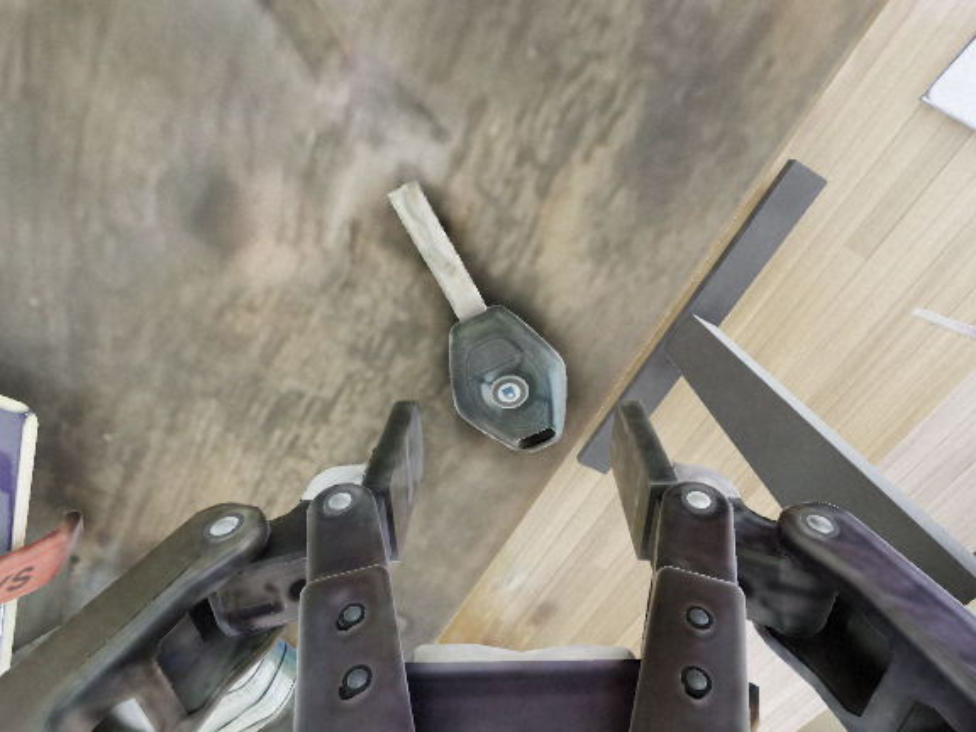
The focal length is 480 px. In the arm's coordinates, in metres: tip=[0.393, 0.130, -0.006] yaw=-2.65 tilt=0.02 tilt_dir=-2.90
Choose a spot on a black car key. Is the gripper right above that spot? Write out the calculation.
Black car key: at (509, 382)
Where the gripper would land: (518, 403)
Error right in the picture ≈ -0.002 m
Error up in the picture ≈ 0.007 m
Picture right, in the arm's axes = (cos(yaw), sin(yaw)) = (cos(-2.65), sin(-2.65)) = (-0.882, -0.472)
Picture up, in the arm's axes = (-sin(yaw), cos(yaw)) = (0.472, -0.882)
Move = error right × picture right + error up × picture up = -0.002 × (-0.882, -0.472) + 0.007 × (0.472, -0.882) = (0.005, -0.005) m
New position = tip + move = (0.393, 0.130) + (0.005, -0.005) = (0.398, 0.125) m
Length of the move = √(0.005² + (-0.005)²) = 0.007 m
Lined up (within 0.02 m)? 0.007 < 0.02, so yes
